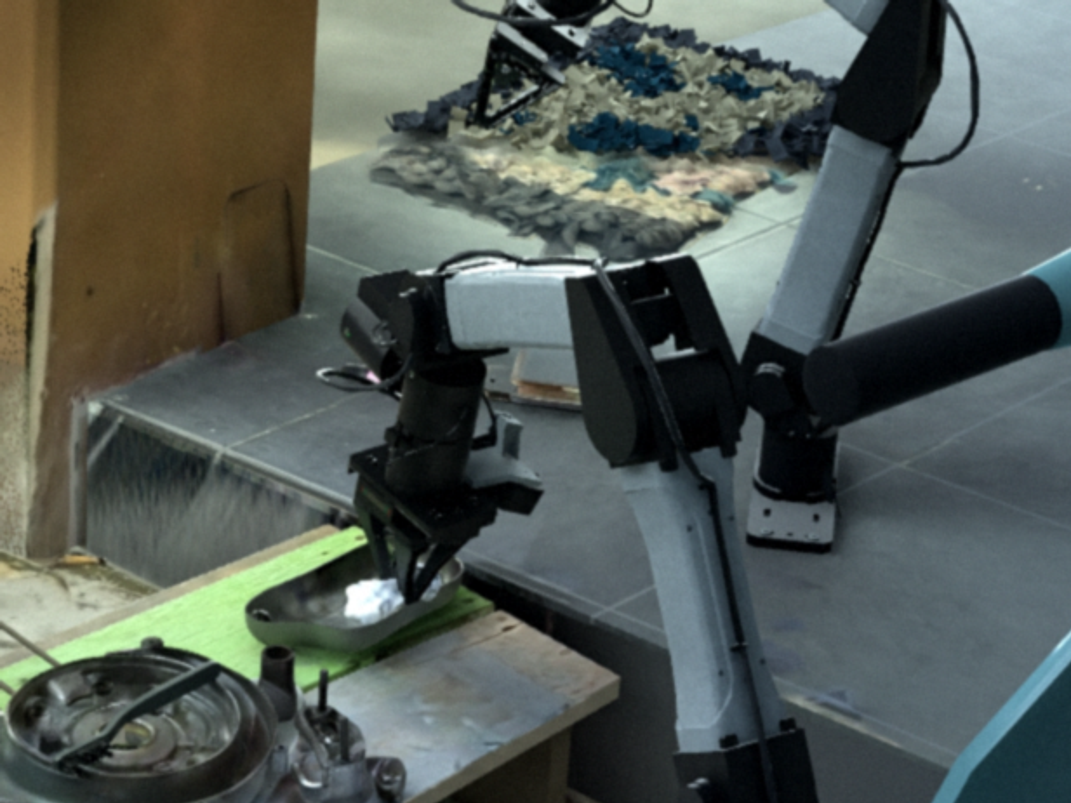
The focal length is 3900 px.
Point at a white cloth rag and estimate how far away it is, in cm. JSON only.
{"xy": [371, 610], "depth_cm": 287.7}
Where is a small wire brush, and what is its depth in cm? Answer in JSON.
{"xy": [91, 748], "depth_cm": 270.6}
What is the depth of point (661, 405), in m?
2.478
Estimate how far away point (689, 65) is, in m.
4.162
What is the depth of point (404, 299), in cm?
272.5
